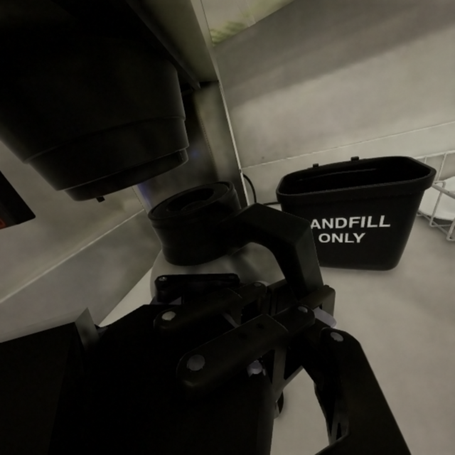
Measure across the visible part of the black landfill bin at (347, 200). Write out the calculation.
Real size ≈ 20.1 cm
Edges: (355, 156), (355, 269)
Size in the image = 269 - 156 = 113 px
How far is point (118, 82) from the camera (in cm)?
10.2
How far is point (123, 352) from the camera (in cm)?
6.0
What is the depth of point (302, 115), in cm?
46.7
